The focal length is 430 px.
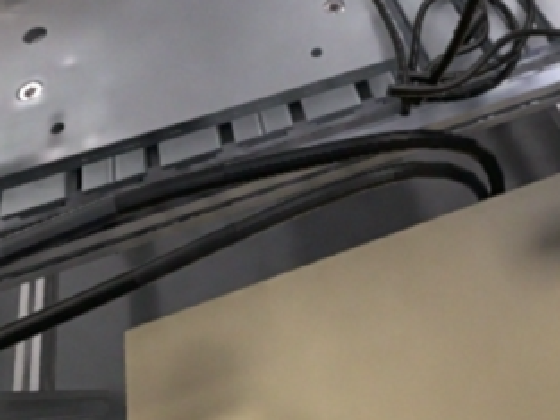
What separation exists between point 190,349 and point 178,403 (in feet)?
0.081

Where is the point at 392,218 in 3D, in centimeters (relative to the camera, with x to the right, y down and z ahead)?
(26.6, 1.5, 96.5)

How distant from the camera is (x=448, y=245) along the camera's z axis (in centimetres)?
24.6

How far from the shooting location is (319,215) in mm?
1014

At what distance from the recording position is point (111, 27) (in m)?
0.275

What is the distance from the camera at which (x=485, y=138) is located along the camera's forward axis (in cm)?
96.7

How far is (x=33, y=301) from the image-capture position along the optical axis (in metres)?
0.907

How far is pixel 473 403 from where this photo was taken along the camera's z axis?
0.719 ft

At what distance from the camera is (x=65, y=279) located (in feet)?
3.666

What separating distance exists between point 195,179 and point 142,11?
0.125m

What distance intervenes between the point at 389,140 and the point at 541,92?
0.099m

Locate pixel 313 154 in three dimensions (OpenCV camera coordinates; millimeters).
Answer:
(20, -30, 222)

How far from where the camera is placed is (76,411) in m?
0.903
